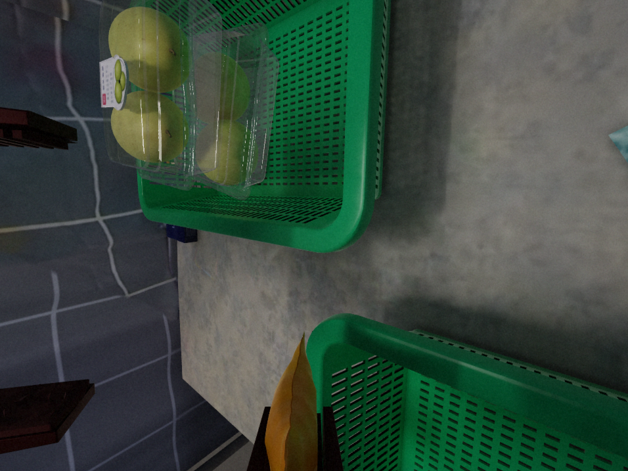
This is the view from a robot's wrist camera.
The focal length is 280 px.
Query: Guess how far the surface at (146, 367) is from the lens. Answer in a sentence.
Result: The depth of the surface at (146, 367) is 575 millimetres.
Query: How far is the green plastic bin at (615, 428) to the yellow snack bag at (293, 464)? Answer in a sentence.
Result: A straight line from the green plastic bin at (615, 428) to the yellow snack bag at (293, 464) would be 110 millimetres long.
Query: Let me check the distance from the surface at (146, 367) to the surface at (54, 228). Answer in a sentence.
Result: The straight-line distance between the surface at (146, 367) and the surface at (54, 228) is 319 millimetres.
Query: For this image, determine the depth of the surface at (81, 181). Answer in a sentence.
Result: Relative to the camera, the surface at (81, 181) sits at a depth of 441 millimetres.
Query: If you measured straight from the surface at (151, 388) to the surface at (293, 236) with a ruler, what would you get? Answer in a sentence.
Result: The vector from the surface at (151, 388) to the surface at (293, 236) has a length of 609 millimetres.
Query: whats closer to the camera the green plastic bin at (615, 428) or the yellow snack bag at (293, 464)
Answer in a sentence.
Result: When the green plastic bin at (615, 428) and the yellow snack bag at (293, 464) are compared by distance to the camera, the closer is the yellow snack bag.
